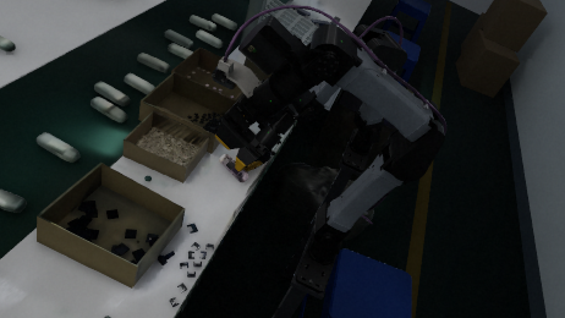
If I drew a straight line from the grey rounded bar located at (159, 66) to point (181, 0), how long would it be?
1.7 ft
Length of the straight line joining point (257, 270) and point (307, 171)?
1.7 ft
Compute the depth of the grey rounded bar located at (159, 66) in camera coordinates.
4.5 ft
